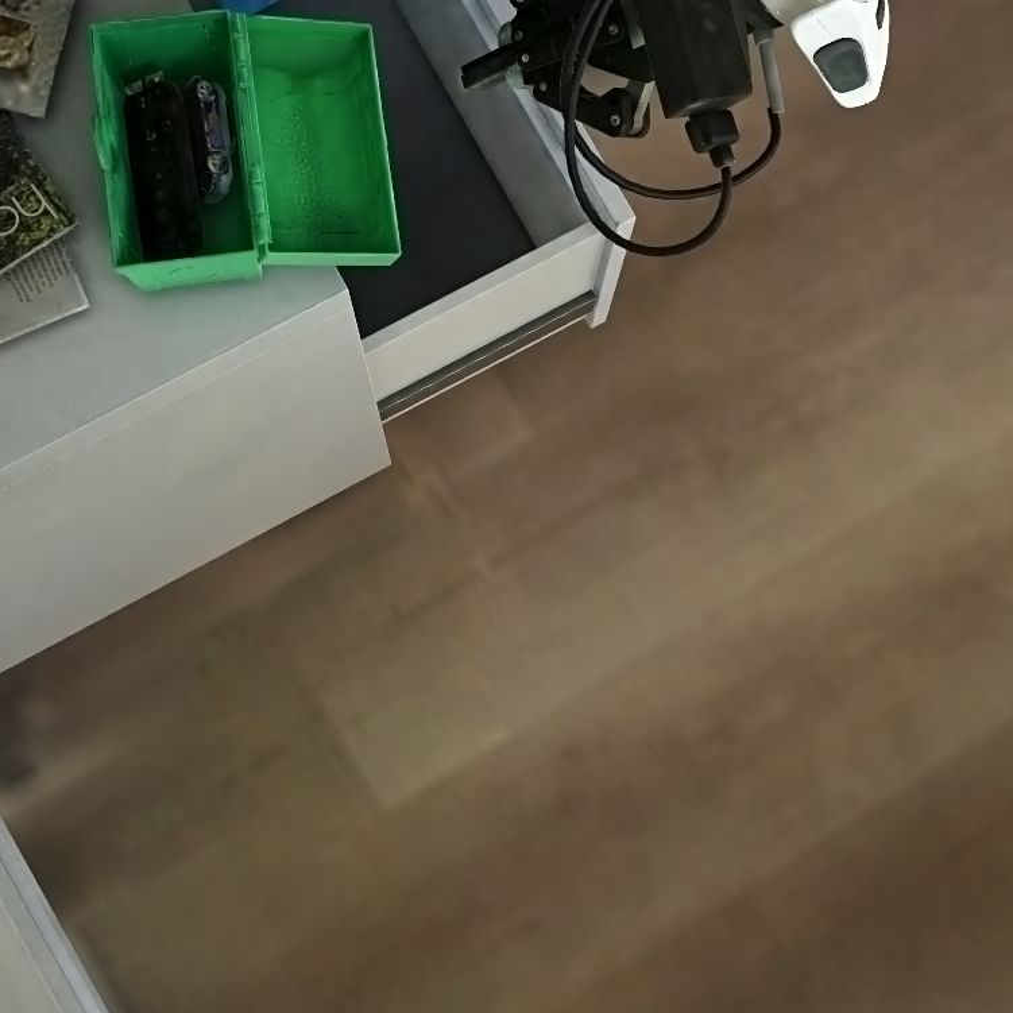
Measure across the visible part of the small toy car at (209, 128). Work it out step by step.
True span ≈ 6.7 cm
Edge pixels: (201, 78), (222, 198)
Apparent span = √((222 - 201)² + (198 - 78)²) = 122 px
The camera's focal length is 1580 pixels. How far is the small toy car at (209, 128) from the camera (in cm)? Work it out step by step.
Distance = focal length × true span / apparent span = 1580 × 6.7 / 122 = 86.8 cm
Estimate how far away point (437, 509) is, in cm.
148.5
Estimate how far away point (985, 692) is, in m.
1.470
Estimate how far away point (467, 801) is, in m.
1.443
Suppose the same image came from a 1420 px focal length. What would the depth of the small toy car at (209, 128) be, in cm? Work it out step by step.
Distance = focal length × true span / apparent span = 1420 × 6.7 / 122 = 78.0 cm
